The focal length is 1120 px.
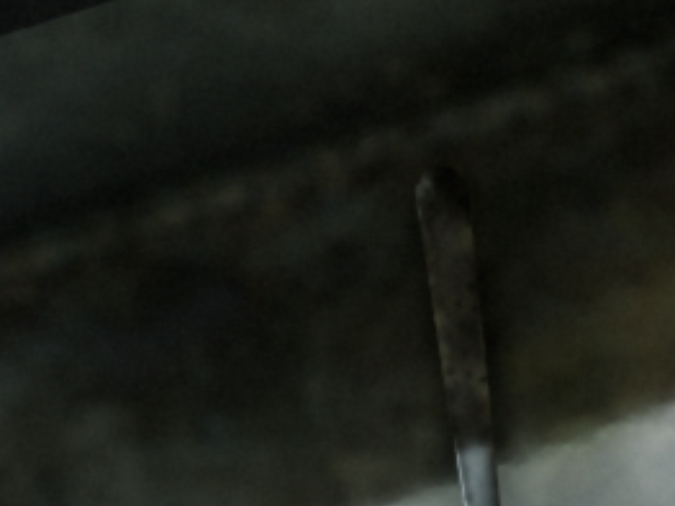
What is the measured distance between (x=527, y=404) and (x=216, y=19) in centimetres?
13.3

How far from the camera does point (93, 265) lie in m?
0.289

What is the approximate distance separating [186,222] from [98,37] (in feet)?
0.356

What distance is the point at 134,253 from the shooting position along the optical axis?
28.8 centimetres

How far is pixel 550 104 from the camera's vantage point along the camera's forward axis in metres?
0.282

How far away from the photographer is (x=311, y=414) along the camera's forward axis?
0.918 ft

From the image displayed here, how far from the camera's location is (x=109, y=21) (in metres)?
0.177

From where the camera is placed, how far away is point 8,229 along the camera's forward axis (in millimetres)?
281

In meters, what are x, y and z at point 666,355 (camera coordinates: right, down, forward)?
(0.082, 0.026, 0.273)

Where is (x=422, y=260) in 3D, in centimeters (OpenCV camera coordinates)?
(2.1, 0.2, 28.1)

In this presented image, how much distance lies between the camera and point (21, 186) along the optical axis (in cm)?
24.9

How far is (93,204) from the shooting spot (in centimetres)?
28.0

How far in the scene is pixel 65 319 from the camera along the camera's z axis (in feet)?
0.944

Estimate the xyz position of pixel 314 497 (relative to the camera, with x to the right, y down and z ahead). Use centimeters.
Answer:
(-0.5, 6.0, 27.8)
